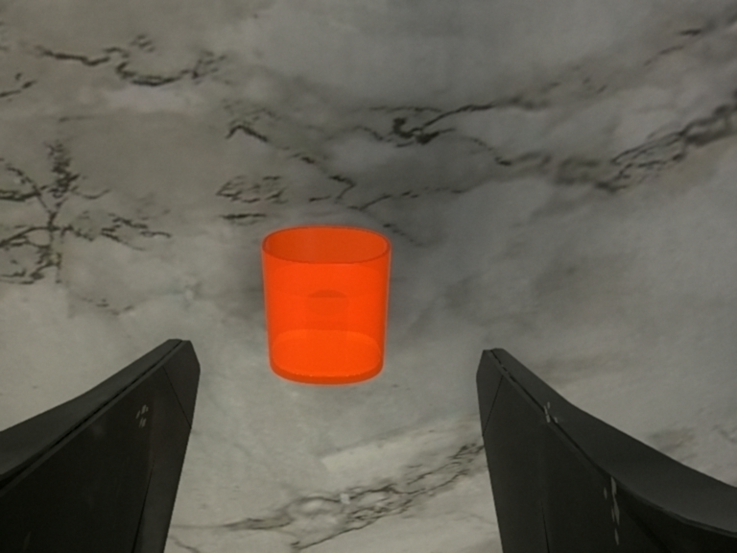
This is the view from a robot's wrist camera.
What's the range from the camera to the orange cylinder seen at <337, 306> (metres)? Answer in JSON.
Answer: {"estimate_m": 0.137}
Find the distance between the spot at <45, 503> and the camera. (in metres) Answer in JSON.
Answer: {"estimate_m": 0.078}
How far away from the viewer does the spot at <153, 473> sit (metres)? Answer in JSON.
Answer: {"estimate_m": 0.115}
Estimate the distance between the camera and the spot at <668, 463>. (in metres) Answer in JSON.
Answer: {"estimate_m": 0.082}
